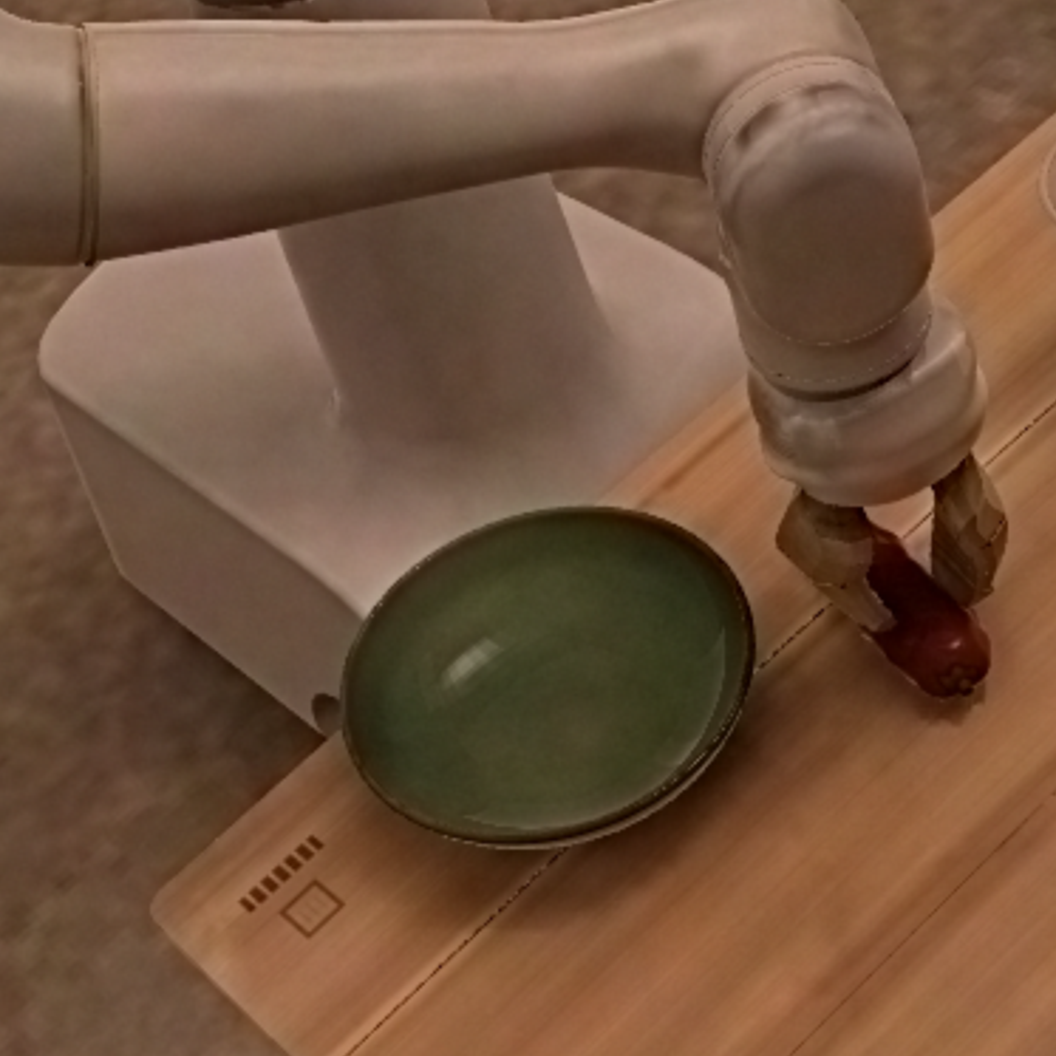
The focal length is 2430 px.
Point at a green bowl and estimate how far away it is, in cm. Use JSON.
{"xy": [646, 669], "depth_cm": 118.1}
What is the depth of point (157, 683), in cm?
195.6
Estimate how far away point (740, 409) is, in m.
1.290
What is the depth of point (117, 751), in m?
1.923
